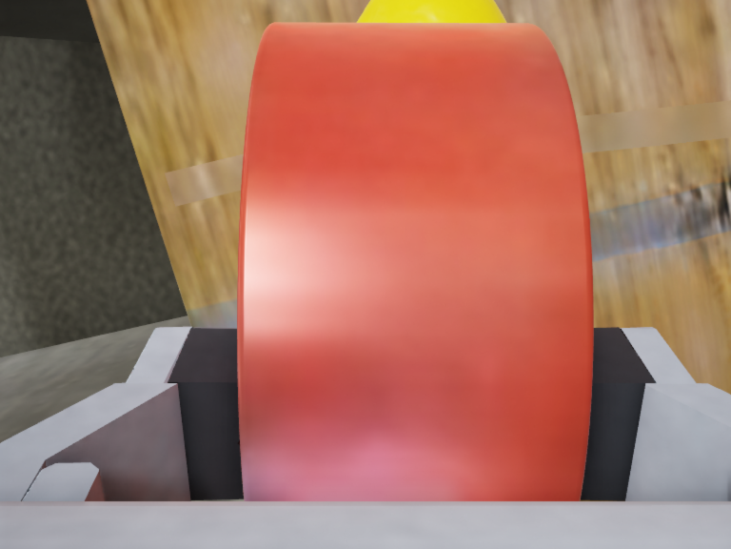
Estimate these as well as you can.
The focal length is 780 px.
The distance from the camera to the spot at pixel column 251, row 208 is 8.8 centimeters.
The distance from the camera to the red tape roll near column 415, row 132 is 9.2 centimeters.
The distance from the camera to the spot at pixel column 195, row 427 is 9.6 centimeters.
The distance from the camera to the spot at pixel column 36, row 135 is 116.1 centimeters.
